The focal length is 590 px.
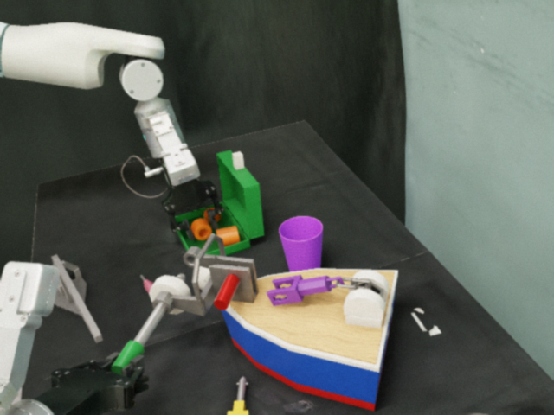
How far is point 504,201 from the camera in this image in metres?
1.150

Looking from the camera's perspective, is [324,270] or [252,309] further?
[324,270]

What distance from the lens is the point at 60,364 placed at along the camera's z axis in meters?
0.779

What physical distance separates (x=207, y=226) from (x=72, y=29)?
358 millimetres

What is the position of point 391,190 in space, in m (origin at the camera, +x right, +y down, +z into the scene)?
(0.300, -0.044, 1.544)

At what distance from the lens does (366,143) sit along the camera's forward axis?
1494mm

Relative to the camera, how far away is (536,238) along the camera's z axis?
1.079 meters

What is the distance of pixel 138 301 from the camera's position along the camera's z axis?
872 millimetres

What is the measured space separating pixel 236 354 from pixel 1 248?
102.3 centimetres

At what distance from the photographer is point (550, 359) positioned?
1.138m

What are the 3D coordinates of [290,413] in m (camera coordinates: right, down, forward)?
(0.015, 0.237, 0.675)

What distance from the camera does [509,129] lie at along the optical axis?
107.3 cm

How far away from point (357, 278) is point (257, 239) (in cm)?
32.8

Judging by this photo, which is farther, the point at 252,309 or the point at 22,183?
the point at 22,183

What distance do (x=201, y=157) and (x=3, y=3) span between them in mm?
541

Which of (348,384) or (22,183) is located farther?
(22,183)

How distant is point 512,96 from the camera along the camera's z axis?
1037mm
